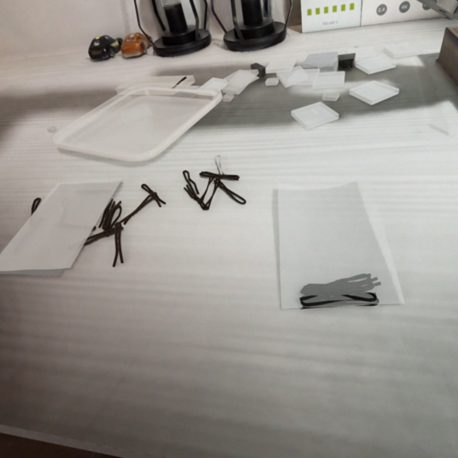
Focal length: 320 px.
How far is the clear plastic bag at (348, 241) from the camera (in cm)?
18.1
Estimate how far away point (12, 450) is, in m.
0.85
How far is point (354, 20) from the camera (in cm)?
47.9
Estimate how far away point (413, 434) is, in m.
0.12
